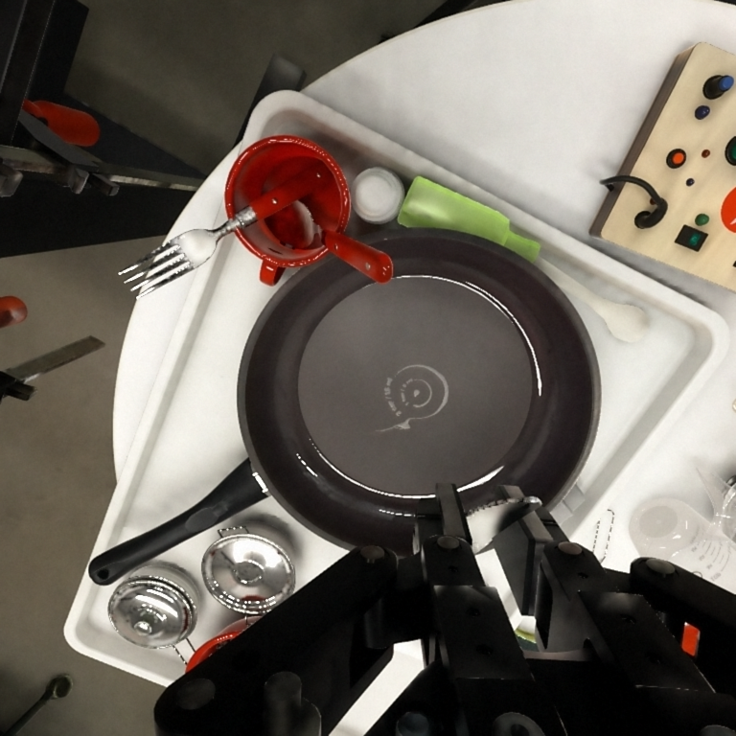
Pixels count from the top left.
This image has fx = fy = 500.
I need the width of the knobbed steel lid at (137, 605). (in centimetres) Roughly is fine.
The width across the knobbed steel lid at (137, 605) works out to 9 centimeters.

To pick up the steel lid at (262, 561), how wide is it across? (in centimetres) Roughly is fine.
A grasp on the steel lid at (262, 561) requires a jaw opening of about 10 centimeters.

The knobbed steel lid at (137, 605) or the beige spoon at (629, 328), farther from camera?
Between the beige spoon at (629, 328) and the knobbed steel lid at (137, 605), the one that lies farther from the camera is the knobbed steel lid.

